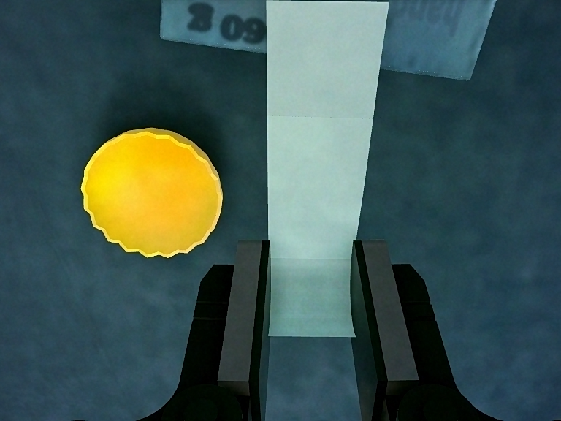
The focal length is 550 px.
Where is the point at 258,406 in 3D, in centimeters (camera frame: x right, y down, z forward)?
(-0.4, 3.3, 9.2)

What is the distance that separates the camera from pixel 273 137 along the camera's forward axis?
99mm

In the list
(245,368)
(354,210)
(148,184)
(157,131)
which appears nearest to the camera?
(245,368)

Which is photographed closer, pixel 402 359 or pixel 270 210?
pixel 402 359

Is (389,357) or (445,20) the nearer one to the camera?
(389,357)

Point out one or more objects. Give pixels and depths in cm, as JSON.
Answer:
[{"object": "yellow scalloped small cup", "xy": [169, 180], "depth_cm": 20.8}, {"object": "long pale strip", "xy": [309, 178], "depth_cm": 10.4}]

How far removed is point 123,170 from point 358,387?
127 millimetres

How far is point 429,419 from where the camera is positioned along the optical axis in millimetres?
79

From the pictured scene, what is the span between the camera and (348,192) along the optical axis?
106 millimetres

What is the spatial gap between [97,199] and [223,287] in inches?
4.01

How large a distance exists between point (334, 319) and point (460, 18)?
2.73 inches

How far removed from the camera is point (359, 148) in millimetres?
100

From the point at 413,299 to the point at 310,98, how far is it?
0.044 meters

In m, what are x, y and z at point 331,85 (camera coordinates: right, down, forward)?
(0.009, -0.021, 0.092)

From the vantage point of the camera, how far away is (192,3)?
4.48 inches

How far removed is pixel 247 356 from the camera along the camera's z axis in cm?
9.1

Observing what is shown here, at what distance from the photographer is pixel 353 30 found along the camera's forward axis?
0.086 metres

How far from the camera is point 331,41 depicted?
0.087 m
